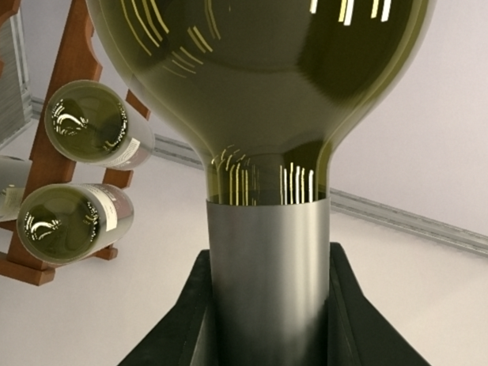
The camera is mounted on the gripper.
How far away does the green wine bottle located at (77,211) sit from the point where this was shot?
~42.5 centimeters.
Left or right: where is the green wine bottle located at (77,211) relative to the jaws?
Left.
